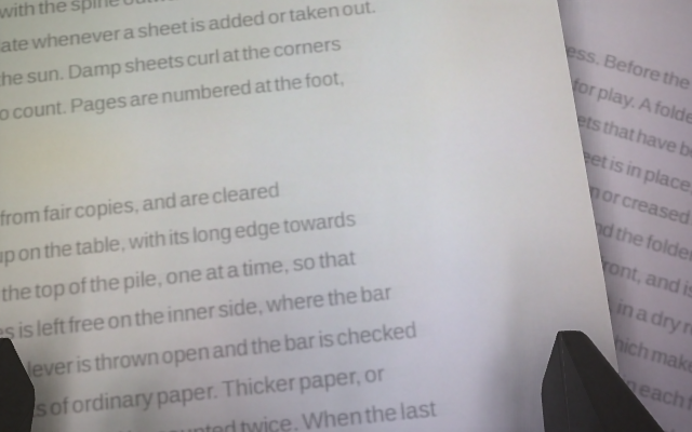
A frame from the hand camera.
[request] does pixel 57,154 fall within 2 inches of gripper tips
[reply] No.
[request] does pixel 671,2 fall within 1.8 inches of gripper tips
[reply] No.
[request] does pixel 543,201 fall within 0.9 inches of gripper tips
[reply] No.
